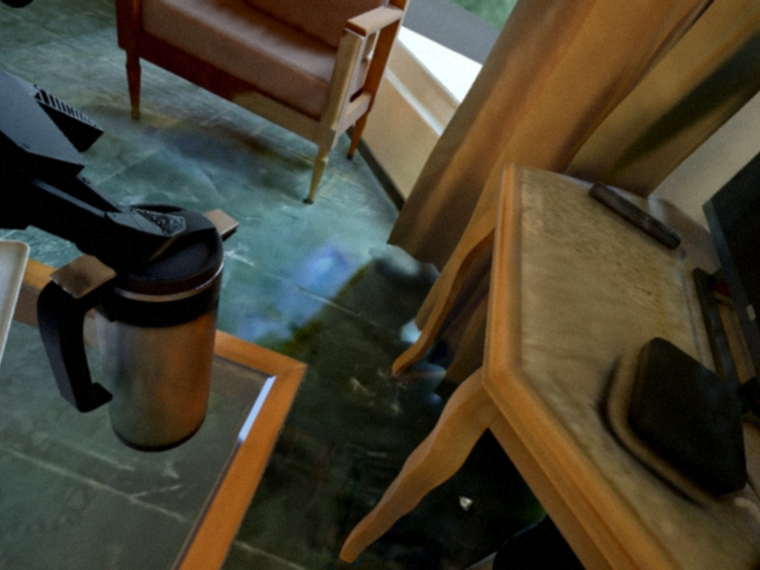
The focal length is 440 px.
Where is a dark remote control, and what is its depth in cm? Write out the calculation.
Location: (617, 204)
Edges: (591, 186), (679, 244)
Apparent size = sqrt((679 - 591)^2 + (244 - 186)^2) = 105 px
Physical size ≈ 17.5 cm
Distance from the camera = focal length * physical size / apparent size = 440 * 17.5 / 105 = 73.3 cm
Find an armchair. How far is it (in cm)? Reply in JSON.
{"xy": [266, 65], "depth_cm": 132.5}
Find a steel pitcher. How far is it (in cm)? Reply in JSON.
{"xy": [168, 353], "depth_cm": 40.0}
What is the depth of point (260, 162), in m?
1.65
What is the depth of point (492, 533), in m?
1.00
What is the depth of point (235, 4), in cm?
147.3
